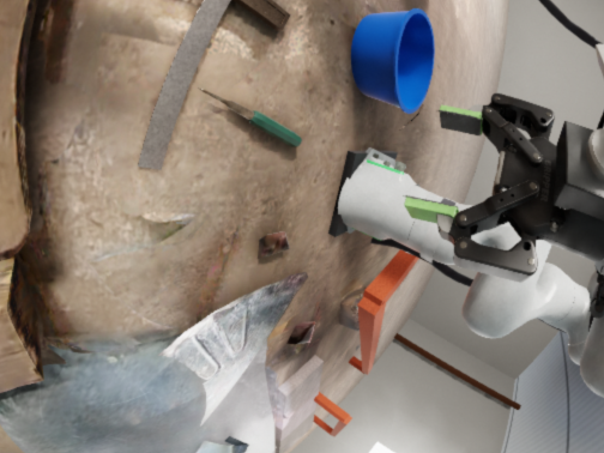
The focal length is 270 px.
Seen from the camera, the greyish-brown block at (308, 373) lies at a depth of 0.804m.
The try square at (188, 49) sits 0.183m from the camera.
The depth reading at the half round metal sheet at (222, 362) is 0.413m.
